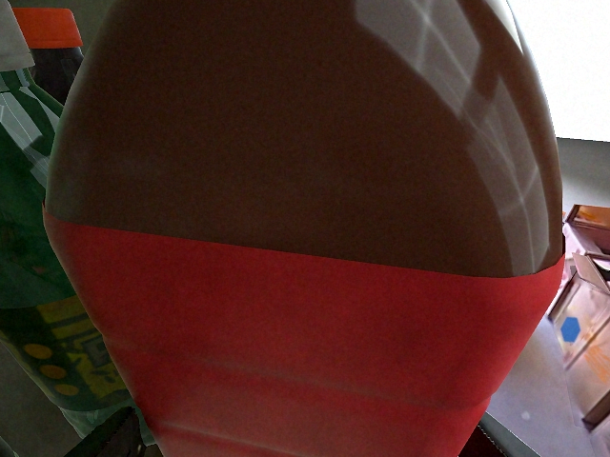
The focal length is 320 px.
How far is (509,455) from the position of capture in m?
0.069

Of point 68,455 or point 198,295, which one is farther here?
point 68,455

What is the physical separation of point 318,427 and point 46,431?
0.217 metres

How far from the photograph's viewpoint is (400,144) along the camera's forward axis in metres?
0.035

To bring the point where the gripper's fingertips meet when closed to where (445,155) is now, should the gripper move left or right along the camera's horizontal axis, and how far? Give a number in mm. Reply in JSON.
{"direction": "right", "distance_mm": 17}

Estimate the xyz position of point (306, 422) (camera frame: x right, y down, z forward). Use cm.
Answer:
(0.0, 3.8, 6.3)

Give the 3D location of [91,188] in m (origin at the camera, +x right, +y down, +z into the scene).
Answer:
(-0.029, -0.006, 0.044)

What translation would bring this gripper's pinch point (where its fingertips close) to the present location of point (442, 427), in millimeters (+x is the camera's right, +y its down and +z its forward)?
(26, -20, -36)

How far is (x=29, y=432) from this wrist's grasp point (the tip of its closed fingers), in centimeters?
20.0

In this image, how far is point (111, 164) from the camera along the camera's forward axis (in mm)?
42

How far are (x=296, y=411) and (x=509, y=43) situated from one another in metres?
0.067

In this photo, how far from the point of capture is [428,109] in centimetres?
3.4

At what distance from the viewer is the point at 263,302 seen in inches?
1.84

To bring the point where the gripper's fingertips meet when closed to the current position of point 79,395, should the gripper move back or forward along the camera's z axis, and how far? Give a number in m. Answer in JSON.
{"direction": "forward", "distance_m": 0.045}

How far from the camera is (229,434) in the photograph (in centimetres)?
7.4

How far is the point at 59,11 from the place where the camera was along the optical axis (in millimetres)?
176

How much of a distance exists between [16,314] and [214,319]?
101mm

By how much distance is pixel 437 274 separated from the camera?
38 millimetres

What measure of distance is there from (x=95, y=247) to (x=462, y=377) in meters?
0.058

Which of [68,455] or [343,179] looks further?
[68,455]

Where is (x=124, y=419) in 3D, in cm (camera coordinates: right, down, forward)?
(-4.7, 5.0, 8.3)

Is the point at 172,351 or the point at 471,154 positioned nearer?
the point at 471,154

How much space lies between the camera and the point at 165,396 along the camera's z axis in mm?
70
